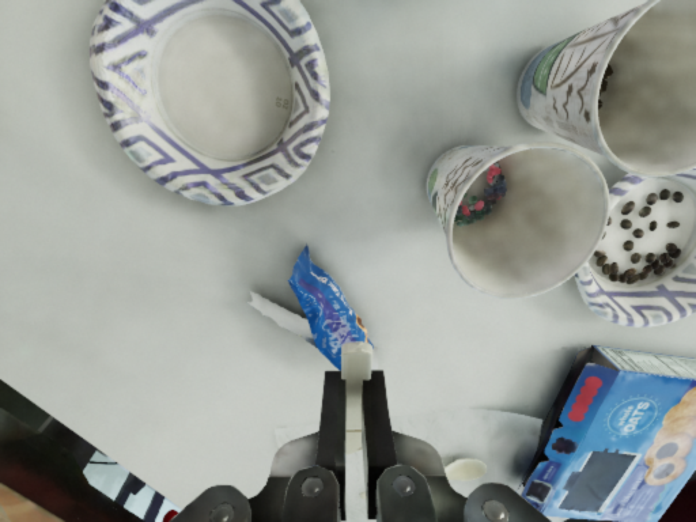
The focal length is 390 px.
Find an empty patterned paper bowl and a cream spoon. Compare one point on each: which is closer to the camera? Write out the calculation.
Empty patterned paper bowl: pixel (248, 101), depth: about 28.2 cm
Cream spoon: pixel (469, 466), depth: about 43.7 cm
Comparison: 28.2 < 43.7
Answer: empty patterned paper bowl
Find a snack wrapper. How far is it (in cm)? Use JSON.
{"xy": [322, 310], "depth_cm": 30.8}
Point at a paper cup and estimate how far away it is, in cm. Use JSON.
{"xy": [505, 245], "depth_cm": 27.3}
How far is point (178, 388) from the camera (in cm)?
38.4
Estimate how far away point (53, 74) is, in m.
0.272
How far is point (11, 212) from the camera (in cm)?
30.9
